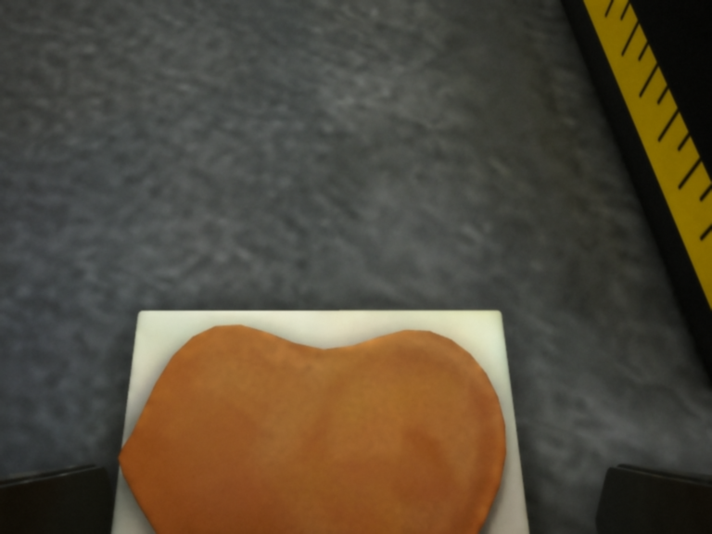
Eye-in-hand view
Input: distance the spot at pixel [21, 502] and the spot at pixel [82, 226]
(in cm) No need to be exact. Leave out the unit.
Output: 6
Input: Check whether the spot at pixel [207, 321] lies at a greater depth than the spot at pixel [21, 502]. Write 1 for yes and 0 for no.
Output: 1
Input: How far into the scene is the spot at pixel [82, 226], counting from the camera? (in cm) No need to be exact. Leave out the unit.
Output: 13
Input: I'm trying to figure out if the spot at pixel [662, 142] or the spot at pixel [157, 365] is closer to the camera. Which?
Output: spot at pixel [157, 365]
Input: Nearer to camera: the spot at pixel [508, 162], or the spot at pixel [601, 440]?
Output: spot at pixel [601, 440]
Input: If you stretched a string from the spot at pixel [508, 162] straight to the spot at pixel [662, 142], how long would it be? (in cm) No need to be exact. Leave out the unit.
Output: 3
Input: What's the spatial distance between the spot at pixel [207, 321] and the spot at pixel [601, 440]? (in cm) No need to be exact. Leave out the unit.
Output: 6
